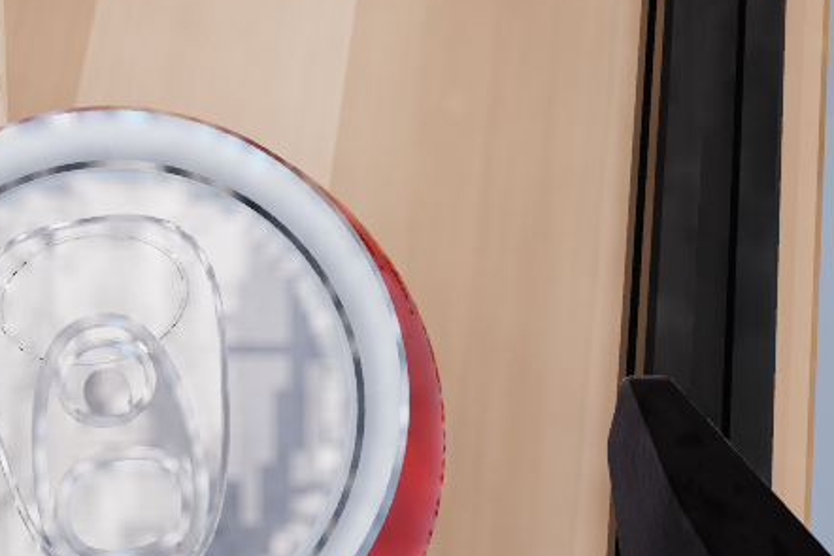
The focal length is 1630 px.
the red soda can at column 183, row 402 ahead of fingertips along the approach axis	7 millimeters
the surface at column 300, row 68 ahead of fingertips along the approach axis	141 millimeters
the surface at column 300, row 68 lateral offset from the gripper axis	right by 24 millimeters
